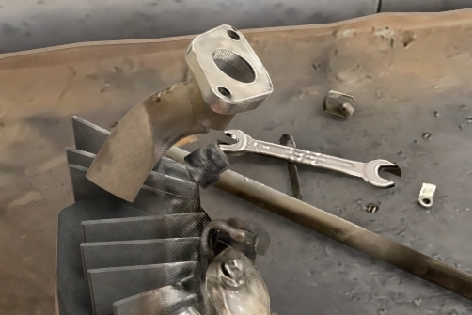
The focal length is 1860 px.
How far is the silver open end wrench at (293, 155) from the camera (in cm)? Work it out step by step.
Real size: about 9.9 cm
Endpoints: (217, 140), (378, 173)
Size in pixels = sqrt((378 - 217)^2 + (173 - 140)^2) = 164 px
Depth = focal length * real size / size in pixels = 1860 * 9.9 / 164 = 112.3 cm
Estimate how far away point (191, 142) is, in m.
1.131
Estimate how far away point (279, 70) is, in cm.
117.6
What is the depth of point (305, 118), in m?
1.145
